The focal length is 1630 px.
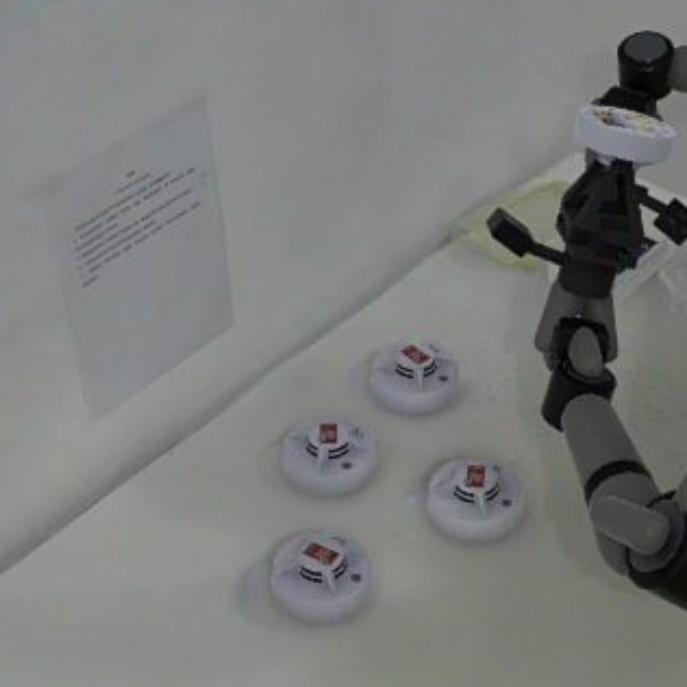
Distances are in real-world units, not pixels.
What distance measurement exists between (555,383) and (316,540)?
275mm

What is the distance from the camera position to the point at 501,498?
1627 mm

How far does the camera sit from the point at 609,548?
138.7cm

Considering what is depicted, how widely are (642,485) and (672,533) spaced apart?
0.109 metres

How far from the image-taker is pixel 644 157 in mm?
1534

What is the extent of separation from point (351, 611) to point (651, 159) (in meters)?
0.515

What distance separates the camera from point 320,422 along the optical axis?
170.2cm

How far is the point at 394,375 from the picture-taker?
1781 mm

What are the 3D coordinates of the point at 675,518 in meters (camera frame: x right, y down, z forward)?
(0.269, 0.142, 1.315)

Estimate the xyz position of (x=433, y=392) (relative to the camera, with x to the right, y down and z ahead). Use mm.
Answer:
(98, 53, 1761)

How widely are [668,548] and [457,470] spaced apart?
1.203 ft

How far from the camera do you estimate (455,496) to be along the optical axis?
1630mm

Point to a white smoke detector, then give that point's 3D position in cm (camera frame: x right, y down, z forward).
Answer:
[472,503], at (12.9, 15.9, 162.1)

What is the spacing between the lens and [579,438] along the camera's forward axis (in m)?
1.503

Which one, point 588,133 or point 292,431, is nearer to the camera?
point 588,133

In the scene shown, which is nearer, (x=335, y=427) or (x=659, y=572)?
(x=659, y=572)

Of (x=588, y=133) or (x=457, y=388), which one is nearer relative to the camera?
(x=588, y=133)

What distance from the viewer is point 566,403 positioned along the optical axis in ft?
5.135
